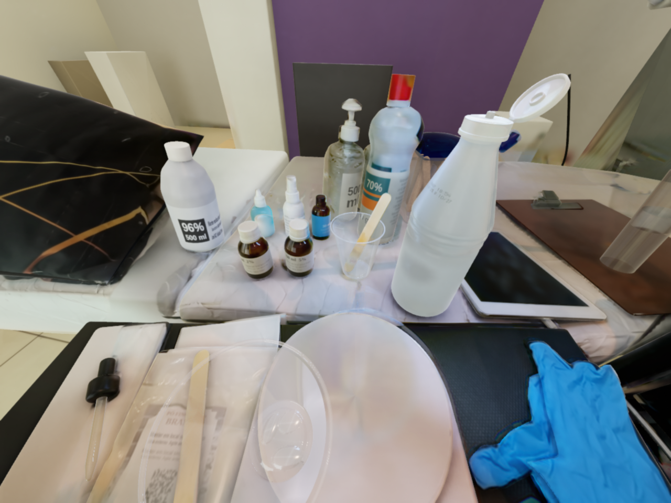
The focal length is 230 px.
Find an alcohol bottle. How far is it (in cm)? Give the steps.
Pixel: (192, 208)
Edge pixels: (177, 161), (210, 250)
Size in pixels = √((210 − 177)² + (250 − 161)²) = 95 px
Real size ≈ 14.5 cm
Distance from the camera = focal length × real size / size in pixels = 230 × 14.5 / 95 = 35.1 cm
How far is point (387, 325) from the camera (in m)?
0.224
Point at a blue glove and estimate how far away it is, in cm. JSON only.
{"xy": [591, 462], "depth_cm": 17.0}
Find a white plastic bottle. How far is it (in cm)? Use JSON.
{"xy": [465, 193], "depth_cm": 19.6}
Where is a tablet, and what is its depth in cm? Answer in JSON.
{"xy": [499, 294], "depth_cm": 31.6}
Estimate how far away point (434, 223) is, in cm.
21.5
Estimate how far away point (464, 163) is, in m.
0.191
